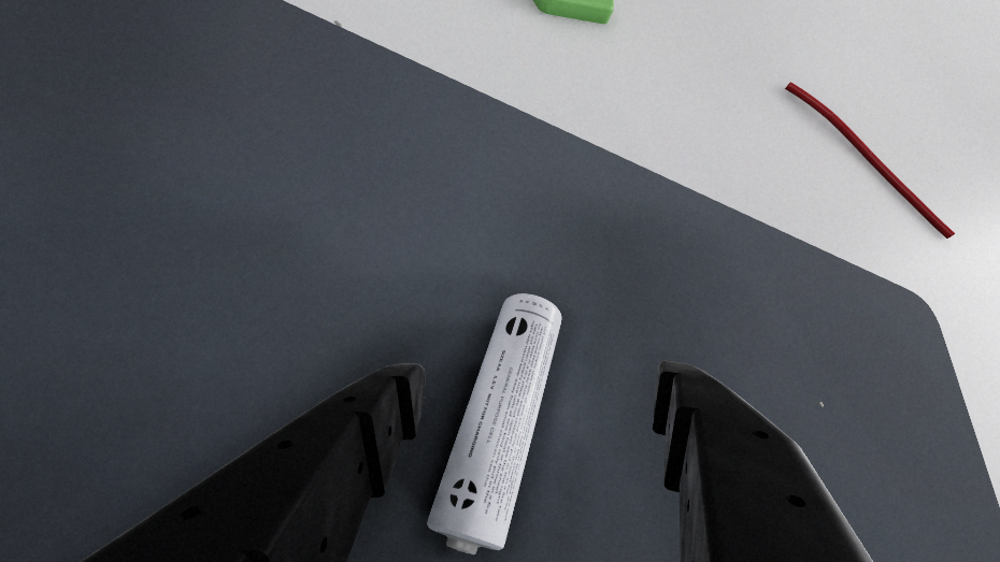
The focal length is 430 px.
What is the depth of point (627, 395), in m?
0.107
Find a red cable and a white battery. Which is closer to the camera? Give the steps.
Red cable: pixel (941, 226), depth ≈ 19.9 cm
White battery: pixel (503, 377), depth ≈ 8.4 cm
Compare the depths: 8.4 < 19.9
Answer: white battery
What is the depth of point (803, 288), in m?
0.149
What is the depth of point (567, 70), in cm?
16.6
